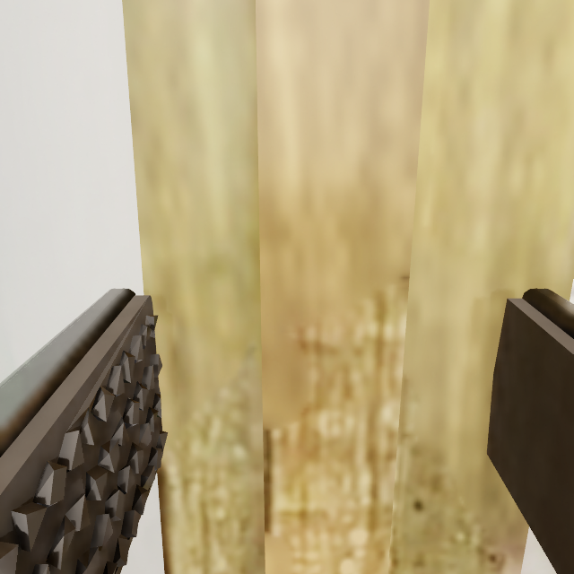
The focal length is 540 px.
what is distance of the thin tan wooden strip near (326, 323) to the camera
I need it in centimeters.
About 8.2 centimeters.

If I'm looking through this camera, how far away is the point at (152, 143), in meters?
About 0.077 meters.

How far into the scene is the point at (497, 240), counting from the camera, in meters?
About 0.082 meters.

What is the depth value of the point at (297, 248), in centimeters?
About 7.9 centimeters.

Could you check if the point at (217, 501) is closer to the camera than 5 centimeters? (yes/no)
No.

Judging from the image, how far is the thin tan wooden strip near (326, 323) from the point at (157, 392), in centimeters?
About 2.7 centimeters.

